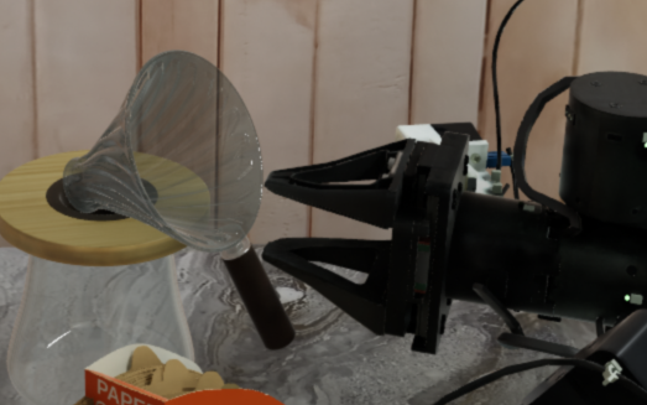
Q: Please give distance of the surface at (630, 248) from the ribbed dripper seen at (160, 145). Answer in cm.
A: Just about 26.8 cm.
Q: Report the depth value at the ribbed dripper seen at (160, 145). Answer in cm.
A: Depth: 101.7 cm.
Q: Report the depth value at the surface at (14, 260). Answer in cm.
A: 120.5 cm.
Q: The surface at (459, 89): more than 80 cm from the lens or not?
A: yes
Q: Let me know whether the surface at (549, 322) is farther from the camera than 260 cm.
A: no
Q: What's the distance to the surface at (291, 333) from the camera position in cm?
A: Roughly 106.7 cm.
